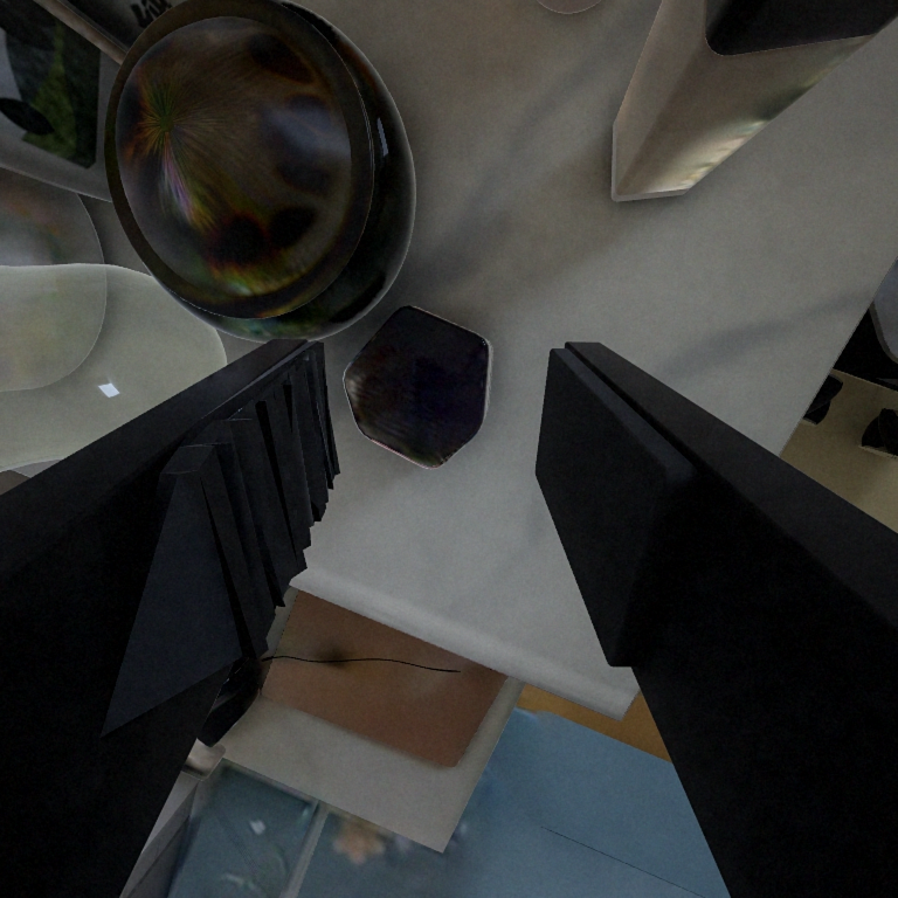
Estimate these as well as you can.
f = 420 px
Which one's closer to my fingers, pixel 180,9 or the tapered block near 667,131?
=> The tapered block near 667,131.
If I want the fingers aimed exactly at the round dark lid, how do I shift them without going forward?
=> 2.1 inches to the left and 2.3 inches up.
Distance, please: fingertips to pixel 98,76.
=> 6.5 inches.
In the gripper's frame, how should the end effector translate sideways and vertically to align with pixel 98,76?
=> 4.3 inches to the left and 3.0 inches up.
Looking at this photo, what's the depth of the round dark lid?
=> 3.9 inches.
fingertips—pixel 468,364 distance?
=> 2.3 inches.
